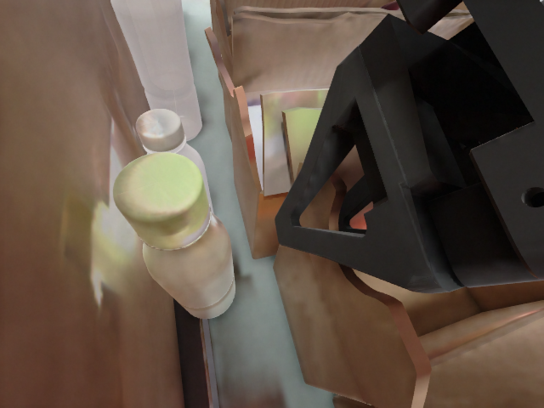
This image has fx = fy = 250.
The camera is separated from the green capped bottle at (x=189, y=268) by 13.7 cm.
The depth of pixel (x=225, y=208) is 31.6 cm.
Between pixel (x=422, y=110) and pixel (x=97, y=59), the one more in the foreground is pixel (x=422, y=110).
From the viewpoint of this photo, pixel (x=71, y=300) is 9.5 cm away.
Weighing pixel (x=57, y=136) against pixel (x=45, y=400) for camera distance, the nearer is pixel (x=45, y=400).
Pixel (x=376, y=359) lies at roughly 9.1 cm from the camera.
